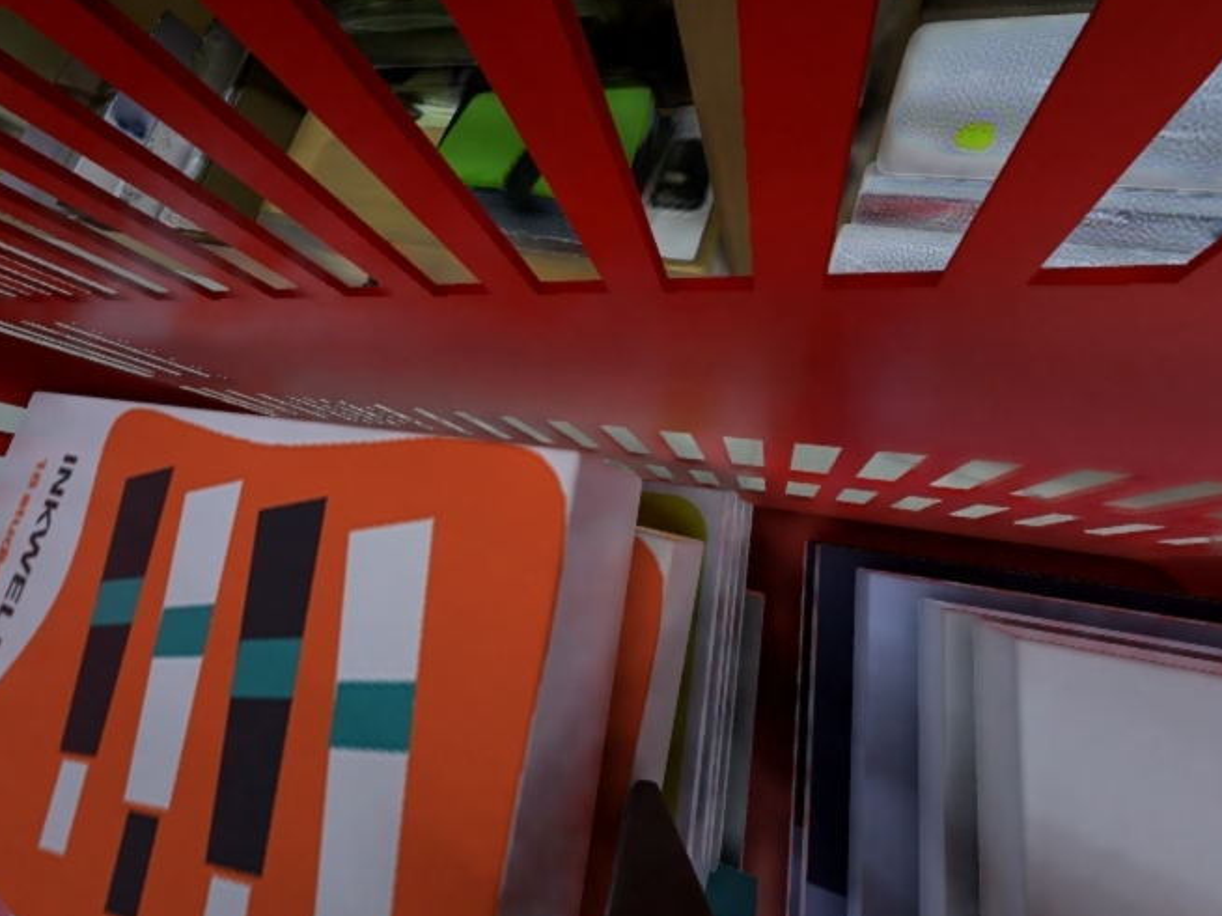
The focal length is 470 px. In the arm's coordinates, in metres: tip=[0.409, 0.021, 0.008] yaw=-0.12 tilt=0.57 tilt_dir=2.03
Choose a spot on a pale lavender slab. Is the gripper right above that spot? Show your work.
Pale lavender slab: at (879, 693)
Going straight down, the gripper lands at: (678, 741)
Offset right in the picture ~ 0.051 m
Offset up in the picture ~ 0.018 m
Picture right, in the arm's axes = (cos(yaw), sin(yaw)) = (cos(-0.12), sin(-0.12)) = (0.993, -0.120)
Picture up, in the arm's axes = (-sin(yaw), cos(yaw)) = (0.120, 0.993)
Move = offset right * picture right + offset up * picture up = 0.051 * (0.993, -0.120) + 0.018 * (0.120, 0.993) = (0.053, 0.012) m
Goal = tip + move = (0.409, 0.021) + (0.053, 0.012) = (0.462, 0.033) m
Distance to move = sqrt(0.053**2 + 0.012**2) = 0.054 m
Lined up (within 0.02 m)? 0.054 >= 0.02, so no
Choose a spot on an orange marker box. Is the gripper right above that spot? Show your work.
Orange marker box: at (653, 605)
Going straight down, the gripper lands at: (678, 741)
Offset right in the picture ~ 0.005 m, ignoring height (the point only appears left of the landing spot because of the viewpoint)
Offset up in the picture ~ 0.041 m
Picture right, in the arm's axes = (cos(yaw), sin(yaw)) = (cos(-0.12), sin(-0.12)) = (0.993, -0.120)
Picture up, in the arm's axes = (-sin(yaw), cos(yaw)) = (0.120, 0.993)
Move = offset right * picture right + offset up * picture up = 0.005 * (0.993, -0.120) + 0.041 * (0.120, 0.993) = (0.010, 0.040) m
Goal = tip + move = (0.409, 0.021) + (0.010, 0.040) = (0.419, 0.061) m
Distance to move = sqrt(0.010**2 + 0.040**2) = 0.041 m
Lined up (within 0.02 m)? 0.041 >= 0.02, so no
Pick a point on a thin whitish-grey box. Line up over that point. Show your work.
Thin whitish-grey box: at (700, 827)
Going straight down, the gripper lands at: (678, 741)
Offset right in the picture ~ 0.003 m
Offset up in the picture ~ -0.025 m
Picture right, in the arm's axes = (cos(yaw), sin(yaw)) = (cos(-0.12), sin(-0.12)) = (0.993, -0.120)
Picture up, in the arm's axes = (-sin(yaw), cos(yaw)) = (0.120, 0.993)
Move = offset right * picture right + offset up * picture up = 0.003 * (0.993, -0.120) + (-0.025) * (0.120, 0.993) = (0.000, -0.025) m
Goal = tip + move = (0.409, 0.021) + (0.000, -0.025) = (0.409, -0.004) m
Distance to move = sqrt(0.000**2 + (-0.025)**2) = 0.025 m
Lined up already (within 0.02 m)? 0.025 >= 0.02, so no
